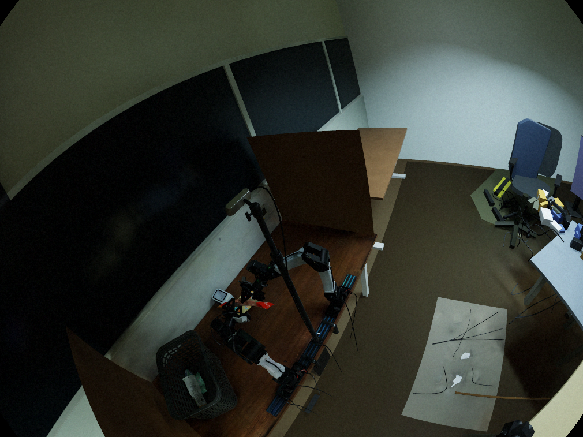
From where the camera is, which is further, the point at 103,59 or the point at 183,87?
the point at 183,87

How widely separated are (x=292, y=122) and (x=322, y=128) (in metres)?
0.541

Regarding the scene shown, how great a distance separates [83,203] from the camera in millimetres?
818

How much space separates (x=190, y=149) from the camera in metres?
1.271

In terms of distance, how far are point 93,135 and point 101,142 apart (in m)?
0.056

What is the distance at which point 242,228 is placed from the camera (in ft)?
5.478

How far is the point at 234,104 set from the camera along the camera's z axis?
1.464 metres

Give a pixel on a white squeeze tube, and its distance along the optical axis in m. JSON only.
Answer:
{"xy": [195, 388], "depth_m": 0.983}

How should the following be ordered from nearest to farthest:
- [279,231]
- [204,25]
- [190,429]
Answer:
1. [190,429]
2. [204,25]
3. [279,231]

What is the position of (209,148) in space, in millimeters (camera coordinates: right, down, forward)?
(-501, -432, 1381)

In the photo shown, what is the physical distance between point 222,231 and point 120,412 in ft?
3.927

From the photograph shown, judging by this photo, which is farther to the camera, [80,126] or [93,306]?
[93,306]

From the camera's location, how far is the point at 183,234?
132.3 centimetres

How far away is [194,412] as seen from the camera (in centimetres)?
72.1

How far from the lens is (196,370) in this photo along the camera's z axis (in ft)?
3.695

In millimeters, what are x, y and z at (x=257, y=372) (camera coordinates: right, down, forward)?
(-178, 806, 1083)

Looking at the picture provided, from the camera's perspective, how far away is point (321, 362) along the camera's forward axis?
1.553 meters

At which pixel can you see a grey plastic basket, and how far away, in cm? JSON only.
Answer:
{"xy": [220, 396], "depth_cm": 77.9}

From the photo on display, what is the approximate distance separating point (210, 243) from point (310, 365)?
92.7cm
